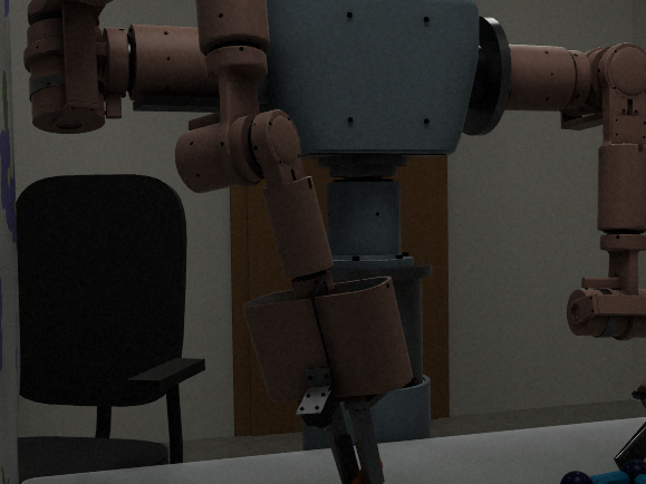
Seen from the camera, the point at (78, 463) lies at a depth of 211 cm.
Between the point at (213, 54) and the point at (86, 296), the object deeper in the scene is the point at (86, 296).
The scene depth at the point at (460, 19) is 125 cm.
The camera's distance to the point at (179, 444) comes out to 206 cm.
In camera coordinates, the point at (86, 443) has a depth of 229 cm.
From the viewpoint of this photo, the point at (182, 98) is 119 cm away.
